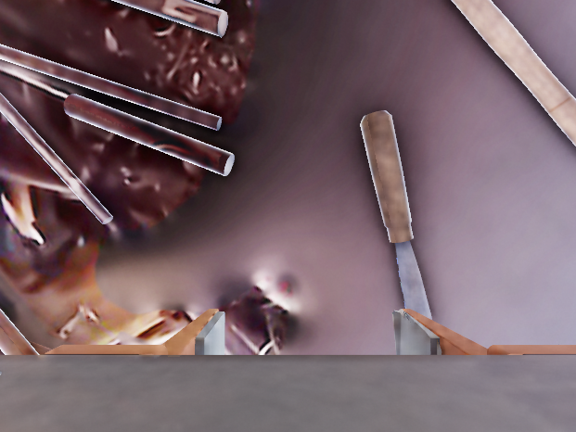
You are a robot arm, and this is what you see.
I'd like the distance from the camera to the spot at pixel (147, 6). approximately 32.0 cm
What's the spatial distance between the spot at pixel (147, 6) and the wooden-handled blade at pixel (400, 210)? approximately 31.2 cm
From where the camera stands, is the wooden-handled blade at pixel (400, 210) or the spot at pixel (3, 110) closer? the wooden-handled blade at pixel (400, 210)
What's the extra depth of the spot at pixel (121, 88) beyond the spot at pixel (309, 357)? approximately 26.1 cm
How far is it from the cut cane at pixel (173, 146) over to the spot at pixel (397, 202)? approximately 22.0 cm
